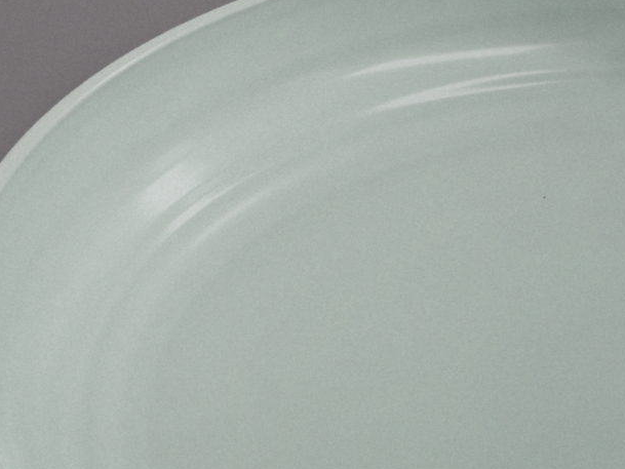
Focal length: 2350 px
Input: Is the camera more than 0.7 meters away from the surface at <246, 343>?
Output: No
Input: Range to the surface at <355, 181>, in m?
Output: 0.377 meters
Input: How much farther from the viewer is the surface at <623, 164> than the surface at <143, 418>, in m?
Output: 0.052 meters
Input: Straight-line distance, the surface at <530, 376> to the surface at <355, 181>, in m?
Output: 0.058 meters
Input: If I'm looking through this camera, how far away is the surface at <95, 190>, in m?
Output: 0.355 meters
Input: Range to the surface at <94, 352>, in m?
Output: 0.336 meters
Input: Say the depth of the surface at <530, 376>. Give it in m.
Output: 0.333 meters
